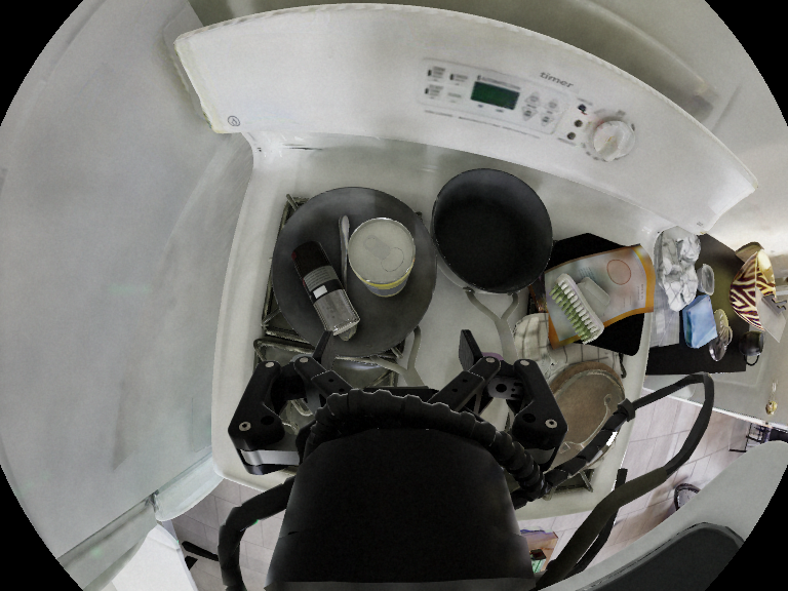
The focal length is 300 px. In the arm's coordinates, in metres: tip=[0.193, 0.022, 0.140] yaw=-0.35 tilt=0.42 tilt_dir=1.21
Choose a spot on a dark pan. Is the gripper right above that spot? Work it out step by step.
Dark pan: pixel (507, 236)
Spot straight below the gripper: (395, 327)
Offset right in the picture ≈ 0.173 m
Offset up in the picture ≈ 0.135 m
Picture right, in the arm's axes = (cos(yaw), sin(yaw)) = (cos(-0.35), sin(-0.35)) = (0.939, -0.343)
Picture up, in the arm's axes = (-sin(yaw), cos(yaw)) = (0.343, 0.939)
Move = offset right · picture right + offset up · picture up = 0.173 · (0.939, -0.343) + 0.135 · (0.343, 0.939) = (0.209, 0.067) m
Goal = tip + move = (0.193, 0.022) + (0.209, 0.067) = (0.402, 0.089) m
Length of the move = √(0.209² + 0.067²) = 0.219 m
Lined up (within 0.02 m)? 0.219 ≥ 0.02, so no
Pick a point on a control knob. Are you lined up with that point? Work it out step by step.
Control knob: pixel (604, 143)
Spot straight below the gripper: (395, 327)
Offset right in the picture ≈ 0.214 m
Offset up in the picture ≈ 0.186 m
Picture right, in the arm's axes = (cos(yaw), sin(yaw)) = (cos(-0.35), sin(-0.35)) = (0.939, -0.343)
Picture up, in the arm's axes = (-sin(yaw), cos(yaw)) = (0.343, 0.939)
Move = offset right · picture right + offset up · picture up = 0.214 · (0.939, -0.343) + 0.186 · (0.343, 0.939) = (0.265, 0.101) m
Goal = tip + move = (0.193, 0.022) + (0.265, 0.101) = (0.458, 0.123) m
Length of the move = √(0.265² + 0.101²) = 0.284 m
Lined up (within 0.02 m)? 0.284 ≥ 0.02, so no
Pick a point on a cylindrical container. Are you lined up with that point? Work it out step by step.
Cylindrical container: pixel (333, 301)
Spot straight below the gripper: (395, 327)
Offset right in the picture ≈ -0.071 m
Offset up in the picture ≈ 0.031 m
Picture right, in the arm's axes = (cos(yaw), sin(yaw)) = (cos(-0.35), sin(-0.35)) = (0.939, -0.343)
Picture up, in the arm's axes = (-sin(yaw), cos(yaw)) = (0.343, 0.939)
Move = offset right · picture right + offset up · picture up = -0.071 · (0.939, -0.343) + 0.031 · (0.343, 0.939) = (-0.056, 0.053) m
Goal = tip + move = (0.193, 0.022) + (-0.056, 0.053) = (0.137, 0.075) m
Length of the move = √((-0.056)² + 0.053²) = 0.077 m
Lined up (within 0.02 m)? 0.077 ≥ 0.02, so no
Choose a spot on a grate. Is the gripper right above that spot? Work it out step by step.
Grate: pixel (274, 312)
Spot straight below the gripper: (395, 327)
Offset right in the picture ≈ -0.165 m
Offset up in the picture ≈ 0.017 m
Picture right, in the arm's axes = (cos(yaw), sin(yaw)) = (cos(-0.35), sin(-0.35)) = (0.939, -0.343)
Picture up, in the arm's axes = (-sin(yaw), cos(yaw)) = (0.343, 0.939)
Move = offset right · picture right + offset up · picture up = -0.165 · (0.939, -0.343) + 0.017 · (0.343, 0.939) = (-0.149, 0.073) m
Goal = tip + move = (0.193, 0.022) + (-0.149, 0.073) = (0.044, 0.095) m
Length of the move = √((-0.149)² + 0.073²) = 0.166 m
Lined up (within 0.02 m)? 0.166 ≥ 0.02, so no
